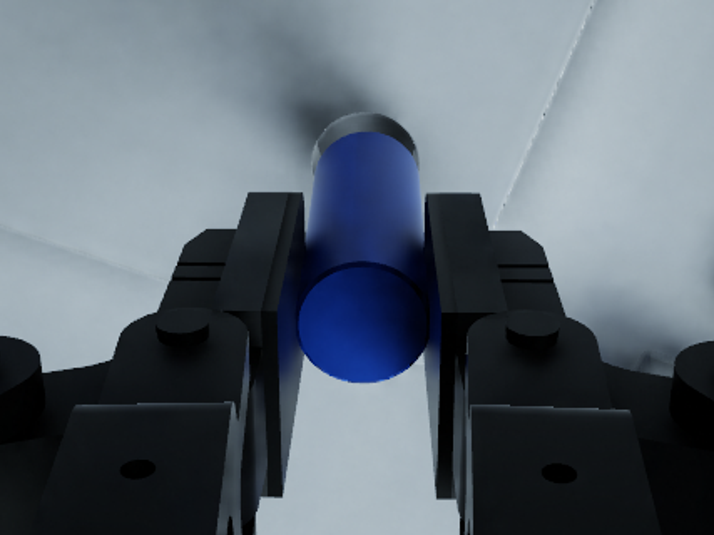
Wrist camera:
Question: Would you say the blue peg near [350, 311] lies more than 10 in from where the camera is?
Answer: No

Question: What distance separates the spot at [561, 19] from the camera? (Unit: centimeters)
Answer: ~18.7 cm

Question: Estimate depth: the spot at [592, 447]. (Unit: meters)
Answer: ~0.089 m

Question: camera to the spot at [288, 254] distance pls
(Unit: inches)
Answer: ~5.3 in

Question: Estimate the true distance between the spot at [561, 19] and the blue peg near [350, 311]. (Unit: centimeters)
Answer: ~6.8 cm

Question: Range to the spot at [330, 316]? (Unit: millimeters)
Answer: ~145 mm

